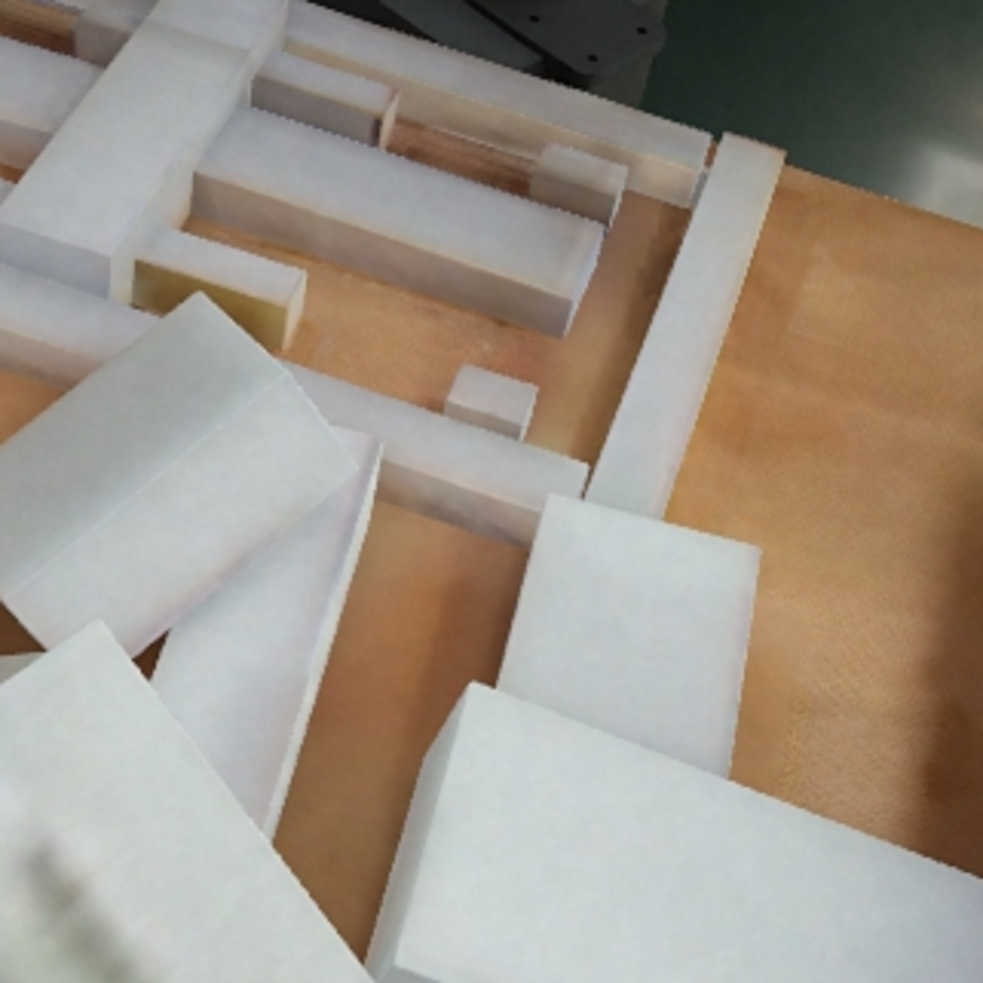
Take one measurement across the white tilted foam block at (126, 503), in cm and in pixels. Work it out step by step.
Physical span ≈ 11.4 cm
Opposite edges: (1, 602), (290, 375)
Span in the image = √((290 - 1)² + (602 - 375)²) = 367 px
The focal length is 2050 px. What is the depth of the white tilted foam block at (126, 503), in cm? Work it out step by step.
Depth = focal length · physical span / span in the image = 2050 · 11.4 / 367 = 63.7 cm
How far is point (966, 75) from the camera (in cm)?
225.4
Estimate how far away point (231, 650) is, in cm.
67.3
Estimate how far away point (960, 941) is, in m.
0.65
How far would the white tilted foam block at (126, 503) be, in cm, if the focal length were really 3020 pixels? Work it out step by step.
Depth = focal length · physical span / span in the image = 3020 · 11.4 / 367 = 93.8 cm
